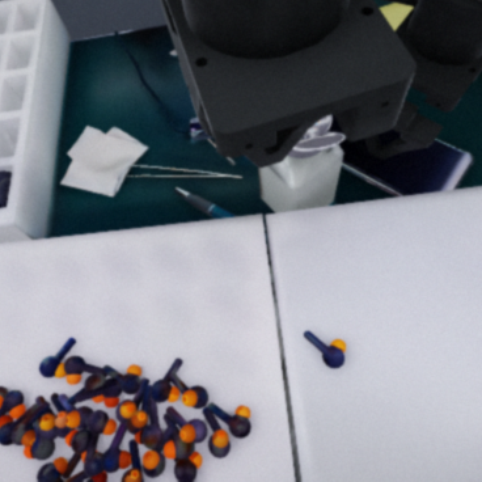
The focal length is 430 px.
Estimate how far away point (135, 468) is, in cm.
29.7
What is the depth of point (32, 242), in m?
0.400
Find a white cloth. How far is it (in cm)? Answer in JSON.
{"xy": [98, 163], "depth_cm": 49.1}
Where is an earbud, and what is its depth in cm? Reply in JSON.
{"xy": [135, 472], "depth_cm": 29.5}
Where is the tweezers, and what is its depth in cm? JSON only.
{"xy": [190, 177], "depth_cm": 46.6}
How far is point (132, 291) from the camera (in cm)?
36.7
